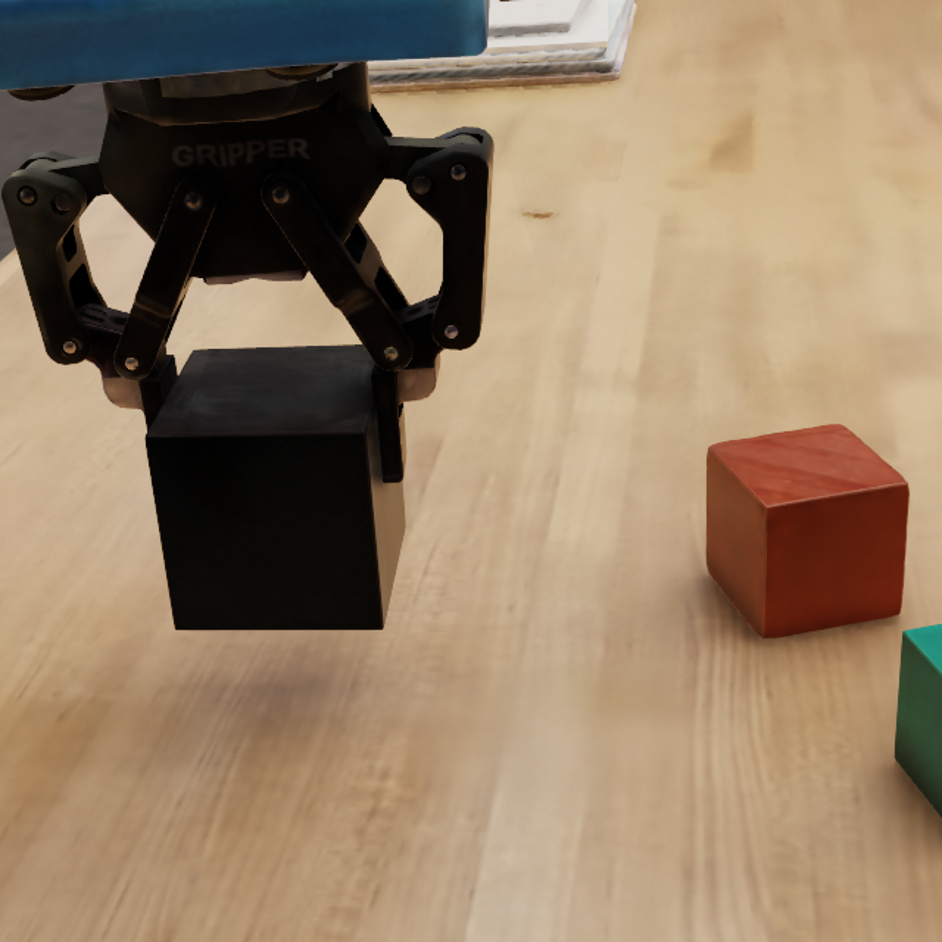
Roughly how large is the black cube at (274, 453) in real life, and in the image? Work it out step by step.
True size ≈ 9.1 cm
Opposite edges: (271, 347), (279, 629)
Size in pixels = √((279 - 271)² + (629 - 347)²) = 282 px
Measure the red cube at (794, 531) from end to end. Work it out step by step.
True size ≈ 7.1 cm
Opposite edges: (706, 546), (907, 514)
Size in pixels = √((907 - 706)² + (546 - 514)²) = 204 px
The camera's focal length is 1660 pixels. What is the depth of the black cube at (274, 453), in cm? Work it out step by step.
Depth = focal length · true size / size in pixels = 1660 · 9.1 / 282 = 53.6 cm
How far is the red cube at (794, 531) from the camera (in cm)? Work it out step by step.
Depth = focal length · true size / size in pixels = 1660 · 7.1 / 204 = 57.8 cm
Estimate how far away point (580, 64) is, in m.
1.219
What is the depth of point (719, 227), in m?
0.917
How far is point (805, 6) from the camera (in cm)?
137.5
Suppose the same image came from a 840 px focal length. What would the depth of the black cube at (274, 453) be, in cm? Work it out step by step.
Depth = focal length · true size / size in pixels = 840 · 9.1 / 282 = 27.1 cm
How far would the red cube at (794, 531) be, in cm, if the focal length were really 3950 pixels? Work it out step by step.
Depth = focal length · true size / size in pixels = 3950 · 7.1 / 204 = 137.5 cm
